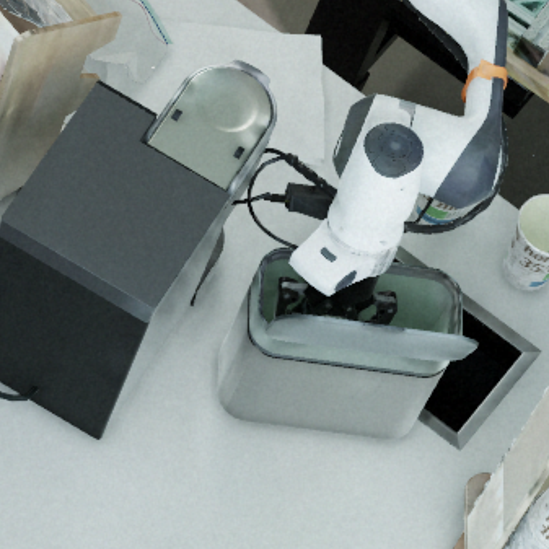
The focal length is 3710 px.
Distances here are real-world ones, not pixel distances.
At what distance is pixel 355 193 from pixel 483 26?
0.899 ft

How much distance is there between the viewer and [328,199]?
427.0 centimetres

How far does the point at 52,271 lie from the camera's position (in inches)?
163.30

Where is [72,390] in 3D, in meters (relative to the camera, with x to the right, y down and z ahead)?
(-0.236, 0.135, 4.320)

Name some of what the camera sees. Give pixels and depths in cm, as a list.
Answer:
- paper cup (525, 256): 455.7 cm

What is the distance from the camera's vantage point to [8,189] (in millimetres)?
4507

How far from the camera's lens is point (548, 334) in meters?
4.603

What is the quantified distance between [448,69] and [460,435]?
96.2 centimetres

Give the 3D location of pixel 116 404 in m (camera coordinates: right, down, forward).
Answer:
(-0.184, 0.152, 4.319)

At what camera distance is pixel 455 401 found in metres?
4.879

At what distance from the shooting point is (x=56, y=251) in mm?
4115

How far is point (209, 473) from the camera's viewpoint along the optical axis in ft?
14.419

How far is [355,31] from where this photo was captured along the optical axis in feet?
16.709
